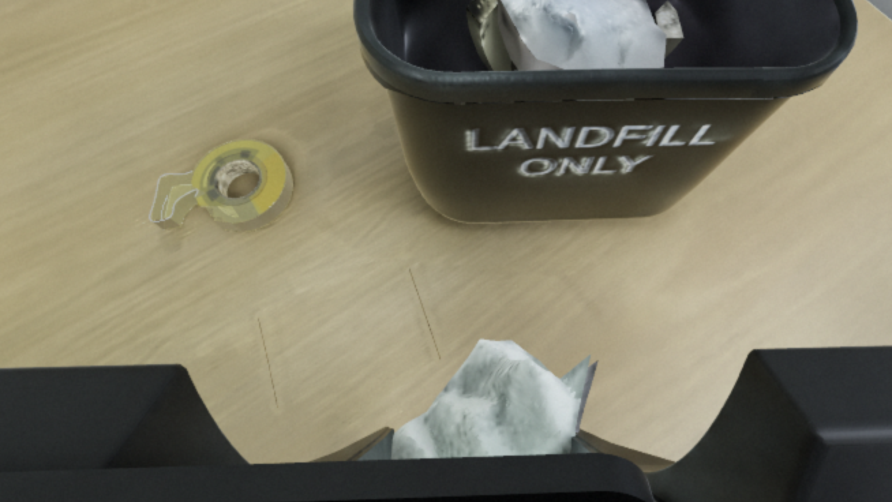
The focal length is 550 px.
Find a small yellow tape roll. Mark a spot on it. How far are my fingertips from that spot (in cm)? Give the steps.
Where the fingertips would meet: pixel (473, 437), depth ≈ 15.3 cm
Small yellow tape roll: pixel (194, 190), depth ≈ 32.5 cm
Forward = object depth − fingertip depth = 32.5 − 15.3 = 17.2 cm
Right of the fingertips ≈ -17.2 cm
Down from the fingertips ≈ -6.8 cm
Distance = √(forward² + right² + down²) = √(17.2² + (-17.2)² + (-6.8)²) = 25.3 cm
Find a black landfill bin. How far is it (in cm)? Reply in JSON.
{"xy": [752, 52], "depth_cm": 27.3}
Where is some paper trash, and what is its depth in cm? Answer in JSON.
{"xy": [488, 32], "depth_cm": 28.2}
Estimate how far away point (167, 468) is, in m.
0.039
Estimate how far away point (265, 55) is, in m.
0.388
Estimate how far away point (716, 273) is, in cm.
33.6
